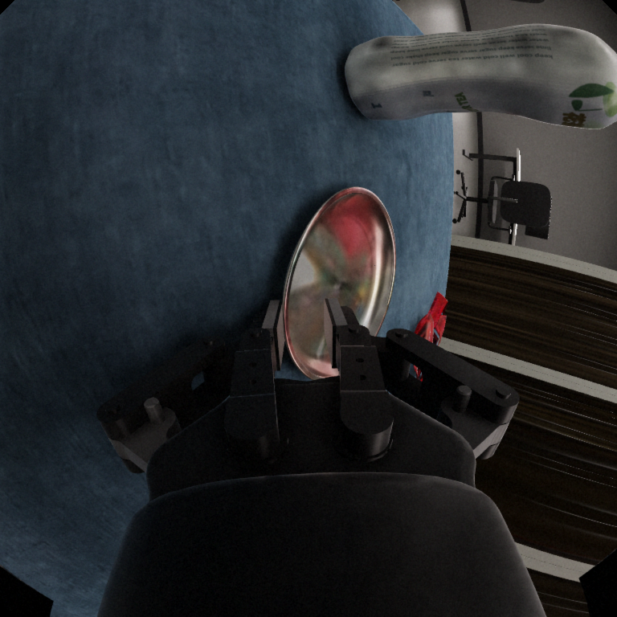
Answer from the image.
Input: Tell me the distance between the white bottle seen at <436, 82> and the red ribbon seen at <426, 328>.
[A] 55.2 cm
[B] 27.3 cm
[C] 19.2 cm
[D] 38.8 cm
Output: [B] 27.3 cm
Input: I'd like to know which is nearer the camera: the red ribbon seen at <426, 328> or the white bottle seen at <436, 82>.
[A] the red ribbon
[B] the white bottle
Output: [B] the white bottle
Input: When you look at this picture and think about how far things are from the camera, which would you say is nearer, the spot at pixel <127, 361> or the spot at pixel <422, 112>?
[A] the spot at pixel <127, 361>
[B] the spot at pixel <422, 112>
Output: [A] the spot at pixel <127, 361>
